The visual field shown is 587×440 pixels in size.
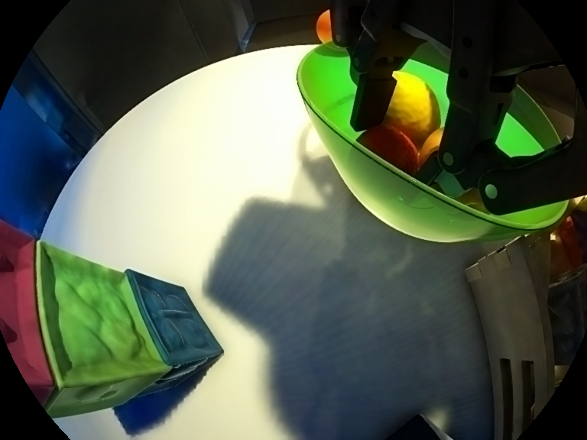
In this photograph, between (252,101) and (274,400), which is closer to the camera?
(274,400)

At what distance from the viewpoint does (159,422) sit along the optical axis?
0.290ft

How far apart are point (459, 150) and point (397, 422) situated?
0.472 feet

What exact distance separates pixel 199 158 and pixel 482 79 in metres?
0.209

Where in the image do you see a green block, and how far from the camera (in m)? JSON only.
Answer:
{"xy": [105, 338], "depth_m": 0.048}

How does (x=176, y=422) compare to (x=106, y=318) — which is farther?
(x=176, y=422)

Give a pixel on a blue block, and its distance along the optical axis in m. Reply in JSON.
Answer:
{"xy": [181, 344], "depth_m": 0.085}

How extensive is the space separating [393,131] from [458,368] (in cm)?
14.9

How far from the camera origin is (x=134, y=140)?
23.9 centimetres

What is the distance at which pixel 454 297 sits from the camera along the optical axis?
0.102 m

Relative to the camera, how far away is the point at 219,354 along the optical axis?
10.5 centimetres

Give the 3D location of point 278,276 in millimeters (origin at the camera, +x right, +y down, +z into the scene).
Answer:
(-9, 35, 128)

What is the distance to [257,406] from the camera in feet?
0.309

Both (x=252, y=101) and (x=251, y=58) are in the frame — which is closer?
(x=252, y=101)

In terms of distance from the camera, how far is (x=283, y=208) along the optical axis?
148 millimetres

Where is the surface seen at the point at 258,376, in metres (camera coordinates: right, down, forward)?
(-0.021, 0.092, 0.103)

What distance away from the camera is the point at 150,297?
0.302ft

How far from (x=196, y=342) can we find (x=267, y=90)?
0.831 feet

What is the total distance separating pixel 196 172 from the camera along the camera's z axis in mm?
180
